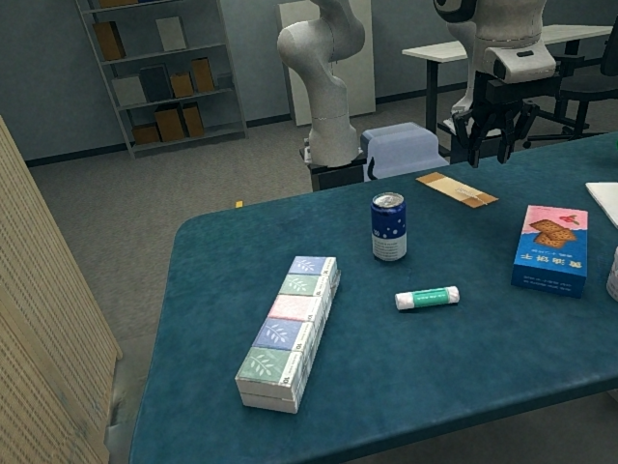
[request] Give me the difference in range between the point at (70,349) and the point at (308,312), the first being farther.
[reply] Roughly 661 mm.
[request] distance from camera to the blue white drink can at (394,237)?
[reply] Roughly 718 mm.
[request] between the point at (543,266) and the point at (81,316) which is further from camera
[reply] The point at (81,316).
[request] Tell me the distance between the camera and the point at (207,309).
[reply] Roughly 701 mm.
[request] which one closer to camera, the point at (308,204) or the point at (566,250)?
[reply] The point at (566,250).
